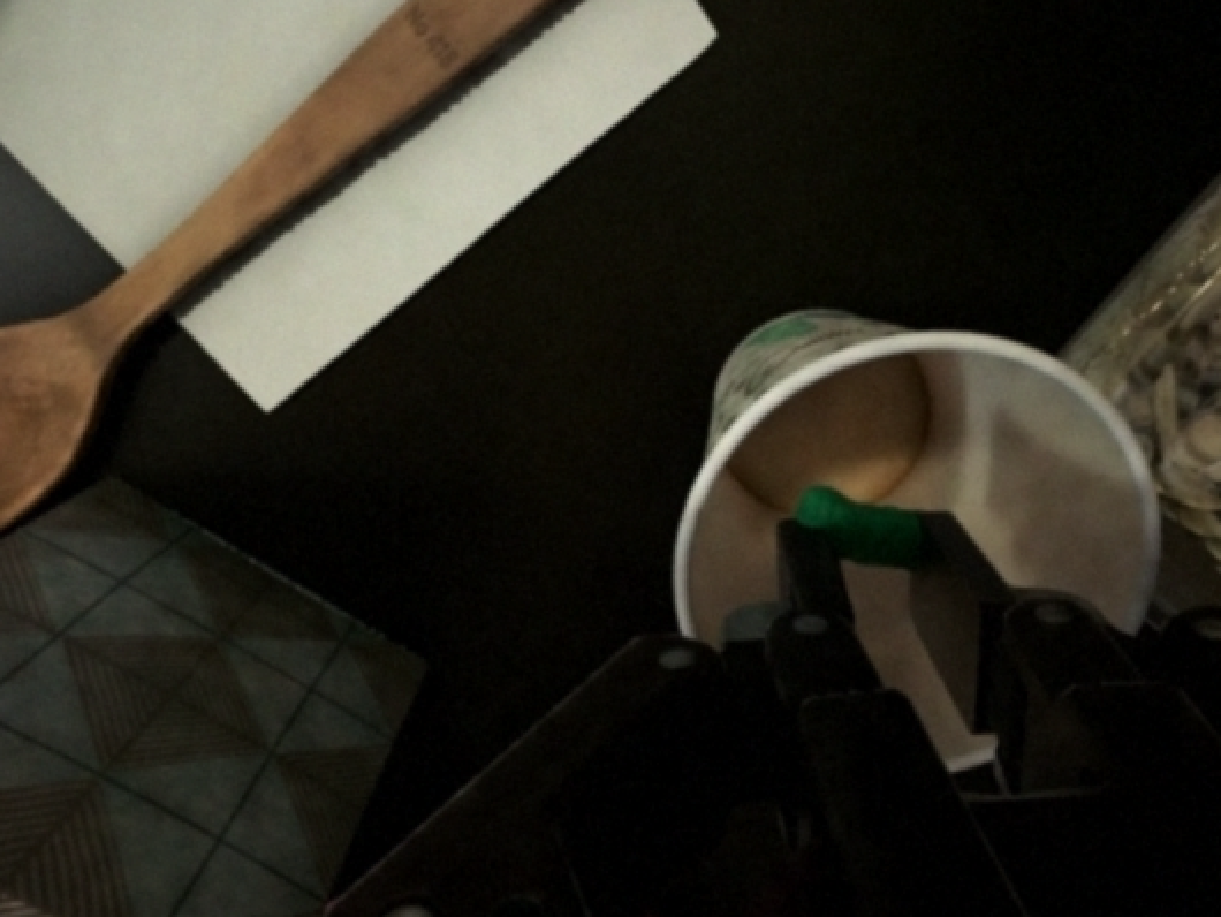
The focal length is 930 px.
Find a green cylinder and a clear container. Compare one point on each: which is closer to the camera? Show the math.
Green cylinder: pixel (862, 535), depth ≈ 16.1 cm
Clear container: pixel (1157, 305), depth ≈ 20.5 cm
Depths: 16.1 < 20.5
Closer to the camera: green cylinder
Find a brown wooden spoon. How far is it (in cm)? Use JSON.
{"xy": [44, 422], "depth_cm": 26.0}
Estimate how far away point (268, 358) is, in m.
0.265
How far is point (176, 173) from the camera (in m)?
0.249
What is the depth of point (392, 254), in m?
0.257
